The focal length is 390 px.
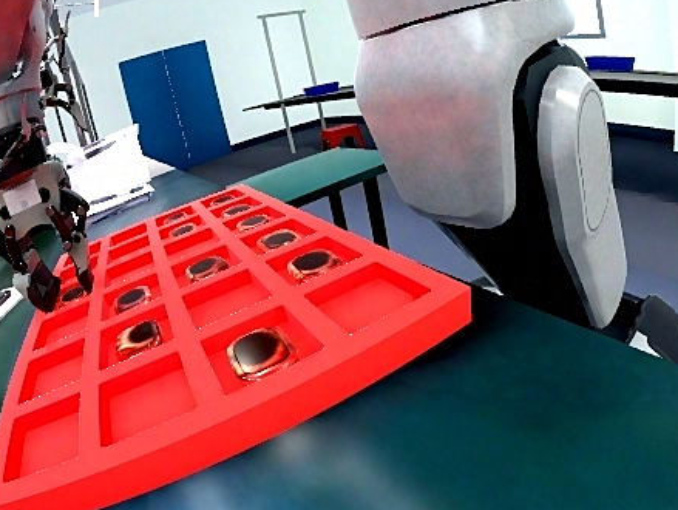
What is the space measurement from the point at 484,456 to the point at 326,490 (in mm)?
62

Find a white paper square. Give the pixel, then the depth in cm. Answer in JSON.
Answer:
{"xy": [0, 312], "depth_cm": 36.1}

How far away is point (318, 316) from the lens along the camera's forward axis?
0.198 metres

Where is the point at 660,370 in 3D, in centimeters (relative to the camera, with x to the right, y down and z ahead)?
(14.8, 5.6, 13.0)

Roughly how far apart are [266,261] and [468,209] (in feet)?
0.609

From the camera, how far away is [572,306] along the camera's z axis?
567mm

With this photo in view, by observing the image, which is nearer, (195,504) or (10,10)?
(195,504)

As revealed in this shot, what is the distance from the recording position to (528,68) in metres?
0.270

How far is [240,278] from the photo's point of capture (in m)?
0.268

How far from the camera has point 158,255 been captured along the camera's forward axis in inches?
13.10

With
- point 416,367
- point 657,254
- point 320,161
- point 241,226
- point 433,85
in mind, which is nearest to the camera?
point 416,367

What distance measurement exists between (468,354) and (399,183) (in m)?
0.245

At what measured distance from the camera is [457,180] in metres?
0.321

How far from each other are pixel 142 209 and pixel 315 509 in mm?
653

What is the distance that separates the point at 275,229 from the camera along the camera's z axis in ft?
1.115

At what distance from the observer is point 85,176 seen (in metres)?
0.758

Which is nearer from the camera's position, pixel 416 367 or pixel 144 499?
pixel 144 499

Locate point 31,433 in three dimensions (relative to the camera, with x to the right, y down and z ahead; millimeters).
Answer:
(-178, 105, 157)
